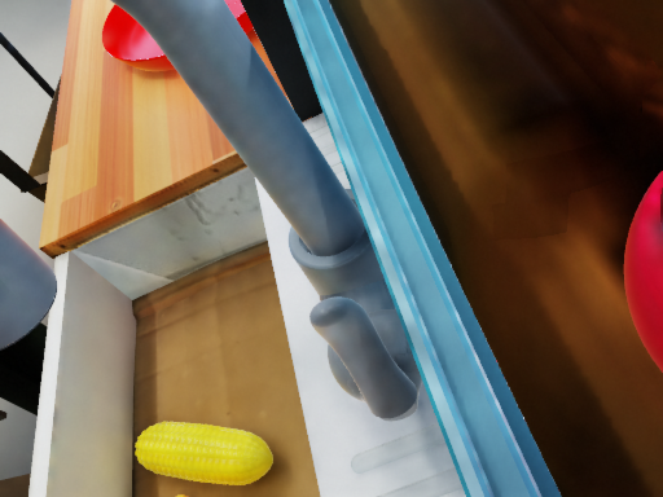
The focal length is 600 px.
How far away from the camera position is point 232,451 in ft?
1.09

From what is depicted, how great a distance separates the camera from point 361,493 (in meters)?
0.23

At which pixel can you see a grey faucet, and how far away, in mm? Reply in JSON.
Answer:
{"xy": [235, 66], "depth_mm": 148}

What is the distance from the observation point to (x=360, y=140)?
0.10m

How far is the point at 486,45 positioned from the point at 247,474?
272 millimetres

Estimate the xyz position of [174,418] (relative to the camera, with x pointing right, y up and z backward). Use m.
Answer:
(-0.103, -0.112, -0.392)

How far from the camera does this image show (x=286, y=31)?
1.082 feet

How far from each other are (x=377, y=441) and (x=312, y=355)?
53 mm

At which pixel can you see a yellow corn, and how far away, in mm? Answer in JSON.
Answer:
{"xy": [233, 454], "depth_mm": 332}

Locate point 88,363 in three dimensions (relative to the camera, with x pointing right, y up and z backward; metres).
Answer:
(-0.156, -0.073, -0.383)

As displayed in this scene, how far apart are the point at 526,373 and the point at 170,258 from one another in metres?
0.37

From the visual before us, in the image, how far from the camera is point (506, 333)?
0.11 m

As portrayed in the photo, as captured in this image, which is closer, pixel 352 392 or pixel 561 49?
pixel 561 49

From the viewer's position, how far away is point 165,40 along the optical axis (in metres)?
0.14

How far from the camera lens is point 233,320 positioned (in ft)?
1.40

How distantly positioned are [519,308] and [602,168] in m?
0.03

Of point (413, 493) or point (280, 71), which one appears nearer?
point (413, 493)

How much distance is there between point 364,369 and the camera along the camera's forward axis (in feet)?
0.59

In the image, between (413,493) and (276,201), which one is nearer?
(276,201)
